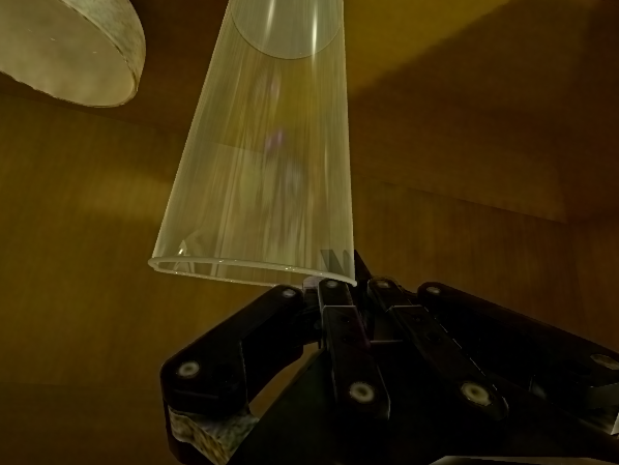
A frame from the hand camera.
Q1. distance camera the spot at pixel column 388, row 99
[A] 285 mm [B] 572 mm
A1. [A] 285 mm

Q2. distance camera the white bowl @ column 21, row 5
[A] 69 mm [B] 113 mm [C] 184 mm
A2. [C] 184 mm

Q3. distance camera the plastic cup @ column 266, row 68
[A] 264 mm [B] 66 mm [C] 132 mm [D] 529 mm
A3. [C] 132 mm

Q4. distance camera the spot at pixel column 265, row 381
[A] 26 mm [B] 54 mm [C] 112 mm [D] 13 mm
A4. [C] 112 mm

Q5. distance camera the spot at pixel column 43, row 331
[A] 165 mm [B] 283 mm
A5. [B] 283 mm

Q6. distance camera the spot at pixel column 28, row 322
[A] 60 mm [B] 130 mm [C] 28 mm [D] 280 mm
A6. [D] 280 mm

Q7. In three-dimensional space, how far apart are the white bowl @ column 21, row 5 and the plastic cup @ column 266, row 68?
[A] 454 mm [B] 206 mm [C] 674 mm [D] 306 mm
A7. [B] 206 mm

